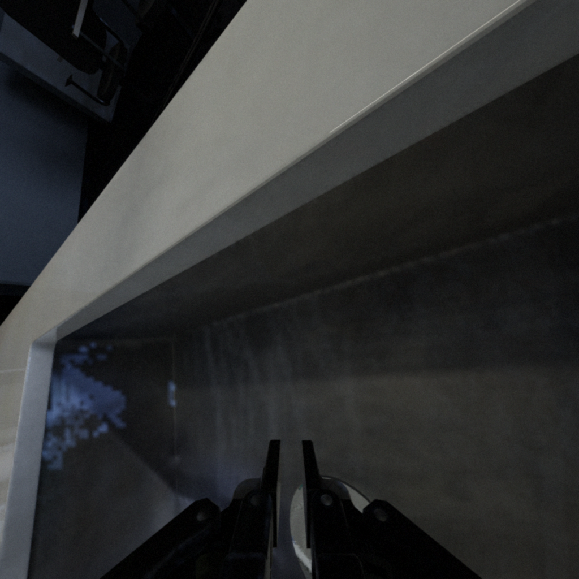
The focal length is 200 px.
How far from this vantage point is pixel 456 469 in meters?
0.15

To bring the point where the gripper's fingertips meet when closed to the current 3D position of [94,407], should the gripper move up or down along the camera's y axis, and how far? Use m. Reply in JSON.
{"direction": "down", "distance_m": 0.057}

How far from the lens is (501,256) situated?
0.504 ft

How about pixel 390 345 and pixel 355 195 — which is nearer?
pixel 355 195

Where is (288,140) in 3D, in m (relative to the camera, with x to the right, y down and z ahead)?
(0.000, -0.046, 0.061)

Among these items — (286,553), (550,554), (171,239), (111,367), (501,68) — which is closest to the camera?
(501,68)

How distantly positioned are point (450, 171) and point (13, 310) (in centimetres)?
60.6

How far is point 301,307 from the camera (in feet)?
0.78

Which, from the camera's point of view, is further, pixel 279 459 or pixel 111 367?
pixel 111 367

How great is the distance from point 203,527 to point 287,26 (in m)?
0.17

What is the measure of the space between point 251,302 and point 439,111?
0.689 ft

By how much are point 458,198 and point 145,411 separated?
1.434ft

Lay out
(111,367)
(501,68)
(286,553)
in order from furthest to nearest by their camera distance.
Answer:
(111,367) → (286,553) → (501,68)

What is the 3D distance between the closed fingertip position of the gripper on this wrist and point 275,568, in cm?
22.4

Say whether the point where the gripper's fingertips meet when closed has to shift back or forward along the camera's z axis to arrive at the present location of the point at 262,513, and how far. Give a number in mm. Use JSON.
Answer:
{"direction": "back", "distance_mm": 47}

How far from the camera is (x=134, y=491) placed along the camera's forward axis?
27.3 centimetres

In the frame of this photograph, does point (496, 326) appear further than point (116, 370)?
No

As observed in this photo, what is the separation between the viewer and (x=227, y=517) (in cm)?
7.6

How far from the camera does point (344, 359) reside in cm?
20.5

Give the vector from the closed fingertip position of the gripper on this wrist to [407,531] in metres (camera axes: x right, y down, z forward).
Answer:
(0.038, -0.021, -0.053)

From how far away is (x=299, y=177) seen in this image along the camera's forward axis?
0.213 ft

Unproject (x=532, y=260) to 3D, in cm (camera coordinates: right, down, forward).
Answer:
(17.7, -2.1, 14.5)

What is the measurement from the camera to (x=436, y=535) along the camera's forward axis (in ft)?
0.50

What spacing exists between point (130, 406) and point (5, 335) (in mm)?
302

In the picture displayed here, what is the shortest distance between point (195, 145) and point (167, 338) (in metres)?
0.36

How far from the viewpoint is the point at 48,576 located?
0.20 m

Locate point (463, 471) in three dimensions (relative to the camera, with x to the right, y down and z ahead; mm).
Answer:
(131, 137, 150)
